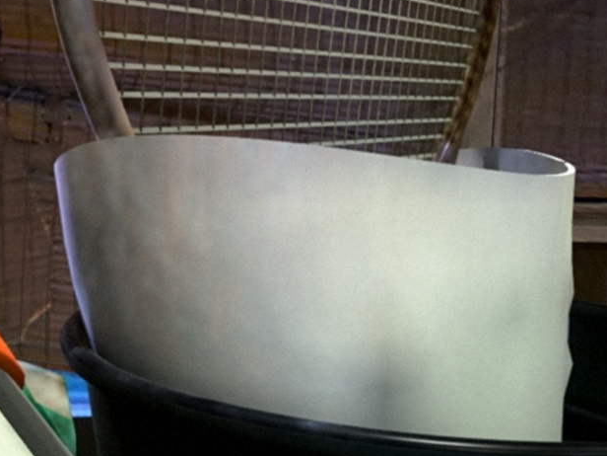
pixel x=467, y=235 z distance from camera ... 26.5 cm
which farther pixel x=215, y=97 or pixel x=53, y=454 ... Pixel x=215, y=97
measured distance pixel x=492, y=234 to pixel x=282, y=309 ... 7.5 cm
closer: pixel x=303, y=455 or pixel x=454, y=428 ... Pixel x=303, y=455
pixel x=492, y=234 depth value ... 27.3 cm
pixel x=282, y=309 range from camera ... 24.5 cm
